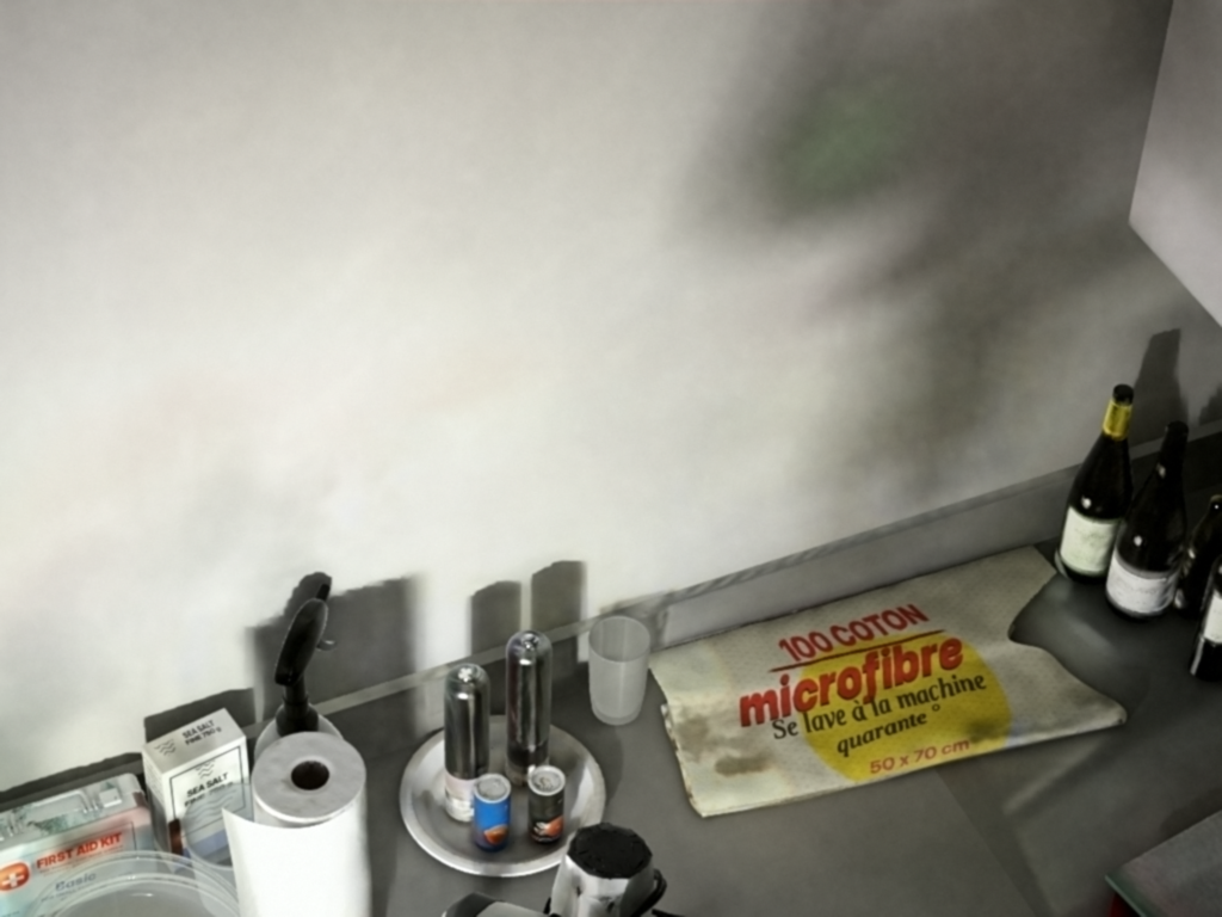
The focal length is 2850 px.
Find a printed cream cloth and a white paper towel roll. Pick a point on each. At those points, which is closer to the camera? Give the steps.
Printed cream cloth: at (866, 653), depth ≈ 334.3 cm
White paper towel roll: at (331, 871), depth ≈ 286.9 cm
Depths: 286.9 < 334.3
Closer to the camera: white paper towel roll
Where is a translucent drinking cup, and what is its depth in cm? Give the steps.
Pixel: (616, 702)
Edge pixels: (619, 616), (619, 724)
Size in pixels = 724 - 616 = 108 px
Actual size ≈ 13.0 cm
Distance from the camera = focal length * actual size / size in pixels = 2850 * 13.0 / 108 = 343.1 cm
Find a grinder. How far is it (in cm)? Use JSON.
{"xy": [523, 671], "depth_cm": 307.8}
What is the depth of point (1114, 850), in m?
3.18
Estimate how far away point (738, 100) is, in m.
2.83
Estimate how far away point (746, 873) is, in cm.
314.0
